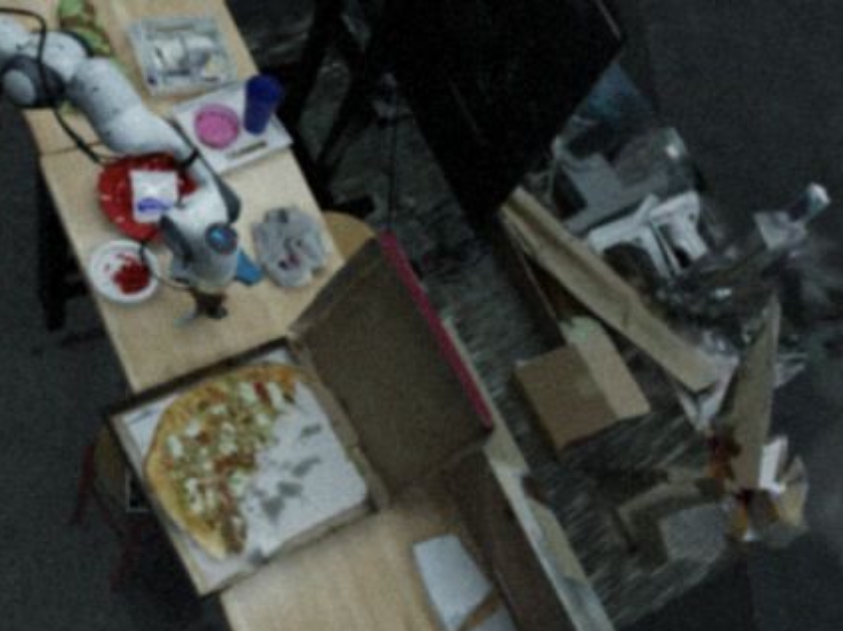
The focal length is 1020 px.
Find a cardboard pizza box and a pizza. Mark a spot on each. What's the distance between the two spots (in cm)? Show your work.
Cardboard pizza box: at (413, 377), depth ≈ 218.1 cm
Pizza: at (190, 476), depth ≈ 220.4 cm
Difference across the image ≈ 52.9 cm
Depth difference = 220.4 − 218.1 = 2.3 cm
Straight-line distance = √(difference across the image² + depth difference²) = √(52.9² + 2.3²) = 52.9 cm
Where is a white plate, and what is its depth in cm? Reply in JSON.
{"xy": [110, 251], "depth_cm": 233.3}
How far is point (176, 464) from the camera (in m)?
2.21
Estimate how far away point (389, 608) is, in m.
2.27
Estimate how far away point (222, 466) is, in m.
2.24
